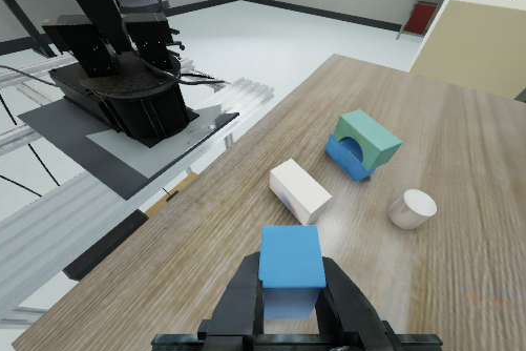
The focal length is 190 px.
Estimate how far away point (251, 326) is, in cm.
6.3
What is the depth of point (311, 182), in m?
0.19
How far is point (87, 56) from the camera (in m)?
0.19
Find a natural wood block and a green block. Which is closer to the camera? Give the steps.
Natural wood block: at (301, 205), depth: about 17.5 cm
Green block: at (360, 125), depth: about 20.3 cm
Depths: 17.5 < 20.3
Closer: natural wood block
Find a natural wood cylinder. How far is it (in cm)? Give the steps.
Pixel: (402, 213)
Endpoints: (397, 225), (427, 195)
Apparent size = sqrt((427 - 397)^2 + (225 - 195)^2) = 42 px
Actual size: about 4.0 cm
Distance = focal length * actual size / apparent size = 190 * 4.0 / 42 = 18.1 cm
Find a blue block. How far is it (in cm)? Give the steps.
Pixel: (300, 284)
Endpoints: (258, 273), (324, 271)
Apparent size = sqrt((324 - 258)^2 + (273 - 271)^2) = 66 px
Actual size: about 2.9 cm
Distance = focal length * actual size / apparent size = 190 * 2.9 / 66 = 8.3 cm
